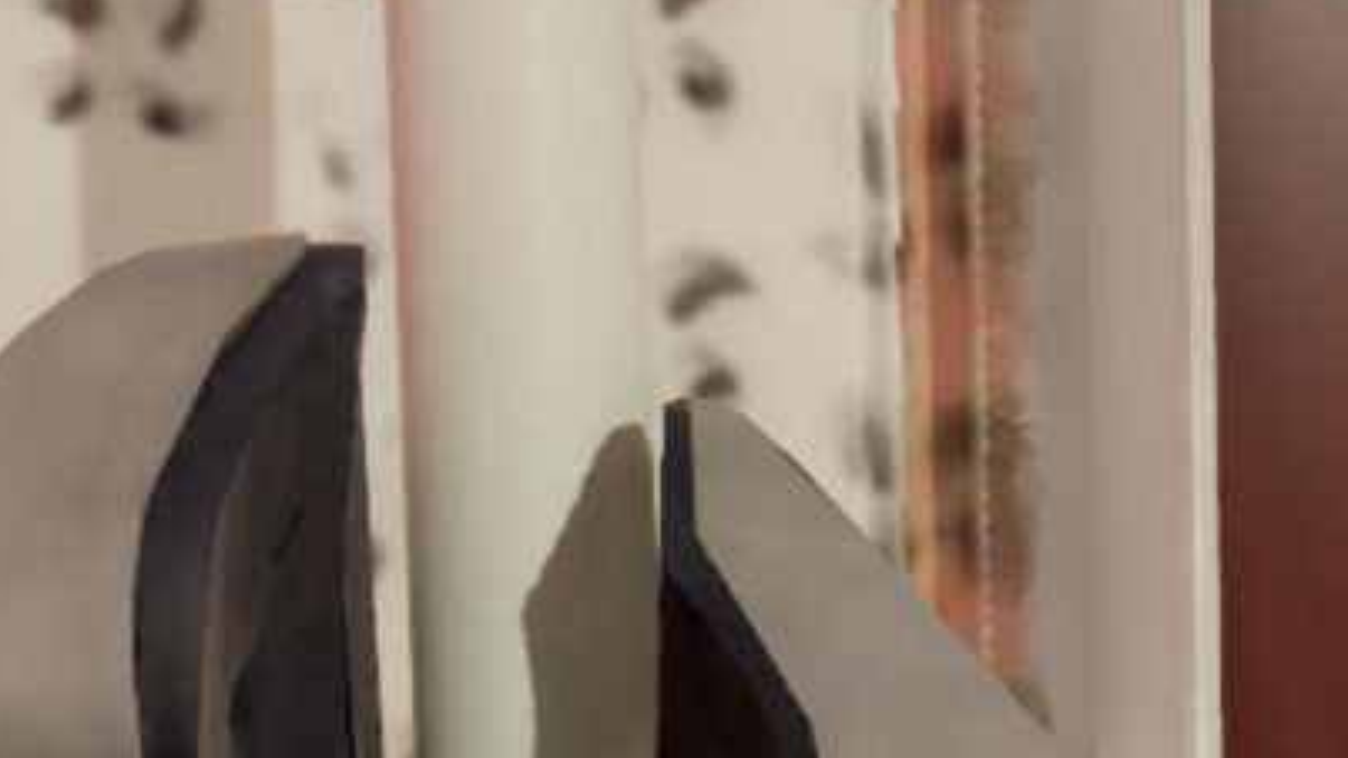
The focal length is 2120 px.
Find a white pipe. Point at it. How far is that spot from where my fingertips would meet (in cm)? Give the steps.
Where the fingertips would meet: pixel (530, 422), depth ≈ 13.0 cm
White pipe: pixel (544, 199), depth ≈ 12.2 cm
Forward = object depth - fingertip depth = 12.2 - 13.0 = -0.8 cm
Right of the fingertips ≈ 0.1 cm
Down from the fingertips ≈ -1.3 cm
Straight-line distance = sqrt(forward^2 + right^2 + down^2) = sqrt((-0.8)^2 + 0.1^2 + (-1.3)^2) = 1.5 cm
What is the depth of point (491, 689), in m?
0.12
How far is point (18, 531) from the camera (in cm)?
8.3
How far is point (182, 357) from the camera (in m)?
0.09
